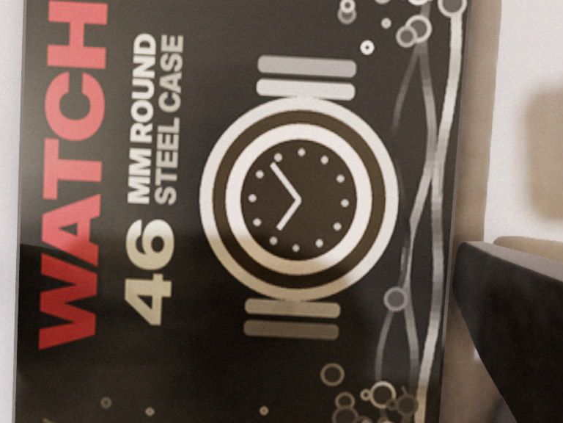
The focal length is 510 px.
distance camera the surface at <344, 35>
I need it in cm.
About 9.6 cm from the camera.
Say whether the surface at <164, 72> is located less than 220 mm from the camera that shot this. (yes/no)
yes
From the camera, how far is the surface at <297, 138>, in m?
Looks like 0.096 m.
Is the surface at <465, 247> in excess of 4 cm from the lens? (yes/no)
yes
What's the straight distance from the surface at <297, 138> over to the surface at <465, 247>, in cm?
roughly 3.6 cm
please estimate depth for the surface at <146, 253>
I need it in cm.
9.5 cm.
